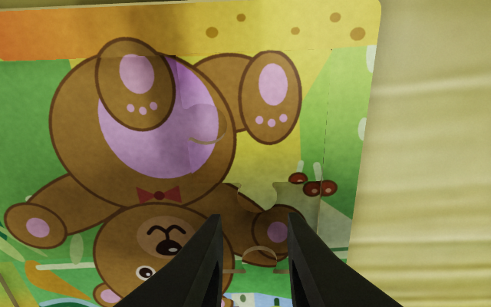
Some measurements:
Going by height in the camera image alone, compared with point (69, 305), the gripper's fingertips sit higher.
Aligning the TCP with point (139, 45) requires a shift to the left.
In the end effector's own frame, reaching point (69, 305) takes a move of 7.8cm to the left, 5.2cm down and 0.8cm forward.
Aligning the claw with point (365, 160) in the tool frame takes 3.6cm to the right and 2.0cm up.
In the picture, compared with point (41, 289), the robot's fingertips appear higher.
